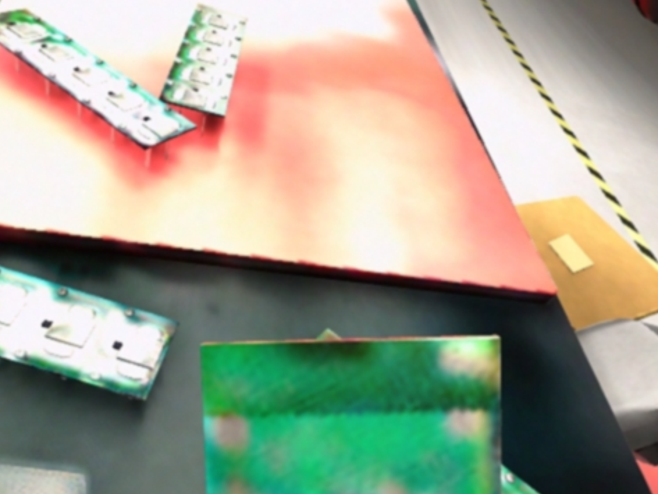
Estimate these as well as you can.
**How far does the camera sit from the board at [209, 81] (centimetres)?**
The estimated depth of the board at [209, 81] from the camera is 37.3 cm.

**How far does the camera sit from the spot at pixel [462, 125] (centimetres)?**
The estimated depth of the spot at pixel [462, 125] from the camera is 49.8 cm.

**How far does the camera sit from the spot at pixel [98, 95] (centimetres)?**
The estimated depth of the spot at pixel [98, 95] from the camera is 32.8 cm.

**How far does the camera sit from the spot at pixel [608, 451] (centimetres)?**
The estimated depth of the spot at pixel [608, 451] from the camera is 29.9 cm.

